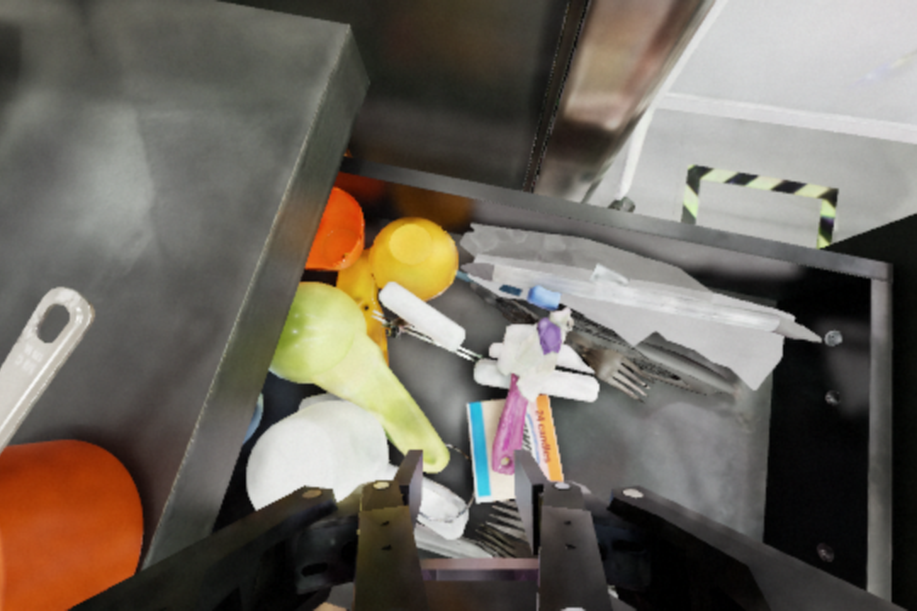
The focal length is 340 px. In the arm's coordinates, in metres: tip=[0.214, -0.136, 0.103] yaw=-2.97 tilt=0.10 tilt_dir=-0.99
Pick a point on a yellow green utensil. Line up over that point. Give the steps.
Yellow green utensil: pixel (348, 370)
Where the gripper would land: (471, 431)
Offset right in the image ≈ -0.092 m
Offset up in the image ≈ 0.045 m
Image right, in the arm's axes = (cos(yaw), sin(yaw)) = (cos(-2.97), sin(-2.97)) = (-0.985, -0.171)
Image up, in the arm's axes = (-sin(yaw), cos(yaw)) = (0.171, -0.985)
Move = offset right × image right + offset up × image up = -0.092 × (-0.985, -0.171) + 0.045 × (0.171, -0.985) = (0.098, -0.029) m
New position = tip + move = (0.214, -0.136) + (0.098, -0.029) = (0.312, -0.165) m
Distance to move = √(0.098² + (-0.029)²) = 0.102 m
Already lined up (within 0.02 m)? 0.102 ≥ 0.02, so no
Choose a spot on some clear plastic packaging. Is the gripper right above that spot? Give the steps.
Clear plastic packaging: pixel (710, 311)
Where the gripper would land: (471, 431)
Offset right in the image ≈ 0.172 m
Offset up in the image ≈ 0.087 m
Image right, in the arm's axes = (cos(yaw), sin(yaw)) = (cos(-2.97), sin(-2.97)) = (-0.985, -0.171)
Image up, in the arm's axes = (-sin(yaw), cos(yaw)) = (0.171, -0.985)
Move = offset right × image right + offset up × image up = 0.172 × (-0.985, -0.171) + 0.087 × (0.171, -0.985) = (-0.155, -0.115) m
New position = tip + move = (0.214, -0.136) + (-0.155, -0.115) = (0.059, -0.251) m
Distance to move = √((-0.155)² + (-0.115)²) = 0.193 m
Lined up (within 0.02 m)? 0.193 ≥ 0.02, so no
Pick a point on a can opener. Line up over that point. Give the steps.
Can opener: pixel (428, 318)
Where the gripper would land: (471, 431)
Offset right in the image ≈ -0.030 m
Offset up in the image ≈ 0.083 m
Image right, in the arm's axes = (cos(yaw), sin(yaw)) = (cos(-2.97), sin(-2.97)) = (-0.985, -0.171)
Image up, in the arm's axes = (-sin(yaw), cos(yaw)) = (0.171, -0.985)
Move = offset right × image right + offset up × image up = -0.030 × (-0.985, -0.171) + 0.083 × (0.171, -0.985) = (0.044, -0.077) m
New position = tip + move = (0.214, -0.136) + (0.044, -0.077) = (0.258, -0.213) m
Distance to move = √(0.044² + (-0.077)²) = 0.089 m
Already lined up (within 0.02 m)? 0.089 ≥ 0.02, so no
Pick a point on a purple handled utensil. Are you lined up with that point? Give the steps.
Purple handled utensil: pixel (535, 360)
Where the gripper would land: (471, 431)
Offset right in the image ≈ 0.047 m
Offset up in the image ≈ 0.053 m
Image right, in the arm's axes = (cos(yaw), sin(yaw)) = (cos(-2.97), sin(-2.97)) = (-0.985, -0.171)
Image up, in the arm's axes = (-sin(yaw), cos(yaw)) = (0.171, -0.985)
Move = offset right × image right + offset up × image up = 0.047 × (-0.985, -0.171) + 0.053 × (0.171, -0.985) = (-0.037, -0.060) m
New position = tip + move = (0.214, -0.136) + (-0.037, -0.060) = (0.177, -0.196) m
Distance to move = √((-0.037)² + (-0.060)²) = 0.070 m
Lined up (within 0.02 m)? 0.070 ≥ 0.02, so no
